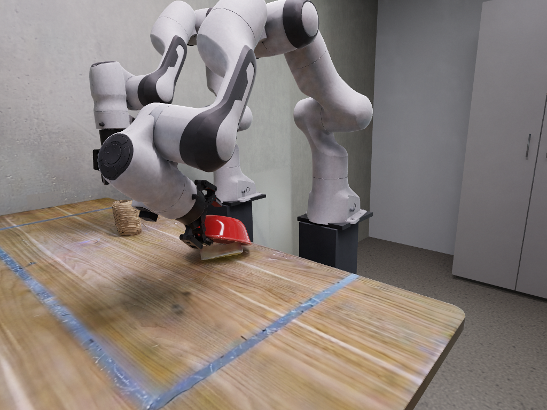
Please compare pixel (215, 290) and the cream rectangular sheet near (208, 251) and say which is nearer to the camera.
pixel (215, 290)
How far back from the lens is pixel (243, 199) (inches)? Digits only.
54.5
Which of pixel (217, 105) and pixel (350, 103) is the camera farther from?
pixel (350, 103)
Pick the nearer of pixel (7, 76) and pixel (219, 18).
pixel (219, 18)
